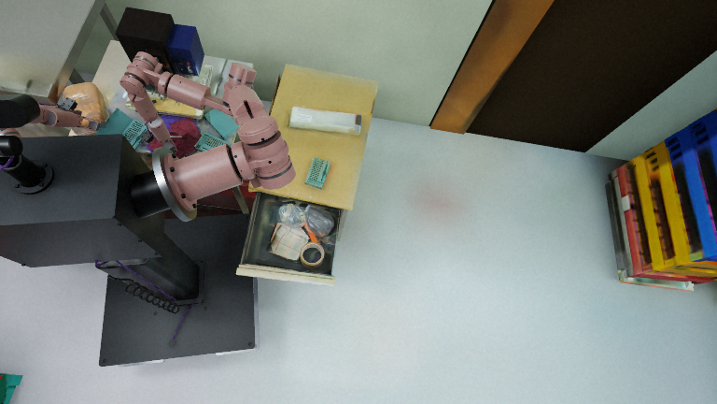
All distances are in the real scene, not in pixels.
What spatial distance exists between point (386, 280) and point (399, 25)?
1.219 m

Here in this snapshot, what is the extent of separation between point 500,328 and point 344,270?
2.801 ft

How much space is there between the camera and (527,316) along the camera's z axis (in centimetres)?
215.1

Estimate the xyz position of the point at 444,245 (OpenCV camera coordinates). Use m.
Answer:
(0.470, 0.236, 2.233)

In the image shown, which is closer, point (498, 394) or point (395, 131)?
point (498, 394)

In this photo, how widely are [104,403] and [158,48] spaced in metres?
1.502

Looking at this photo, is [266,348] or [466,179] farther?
[466,179]

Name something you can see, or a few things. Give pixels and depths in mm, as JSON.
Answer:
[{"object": "small teal type holder", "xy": [319, 167], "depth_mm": 1612}, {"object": "crumpled clear bag", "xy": [289, 214], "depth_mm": 1644}]

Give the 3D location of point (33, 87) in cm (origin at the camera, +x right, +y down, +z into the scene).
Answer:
(-105.8, -37.2, 133.4)

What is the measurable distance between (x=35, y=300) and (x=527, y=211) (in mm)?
2539

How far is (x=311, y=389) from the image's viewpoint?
1.877m

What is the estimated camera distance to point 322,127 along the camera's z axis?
1.673 meters

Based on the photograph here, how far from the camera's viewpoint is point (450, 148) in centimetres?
247.6

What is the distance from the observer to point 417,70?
2.069 metres

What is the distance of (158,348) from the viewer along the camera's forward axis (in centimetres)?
156.9

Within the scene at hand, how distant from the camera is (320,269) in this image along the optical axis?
5.228 feet

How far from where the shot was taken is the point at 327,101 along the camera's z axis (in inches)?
68.80

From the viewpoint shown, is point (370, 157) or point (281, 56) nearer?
point (281, 56)
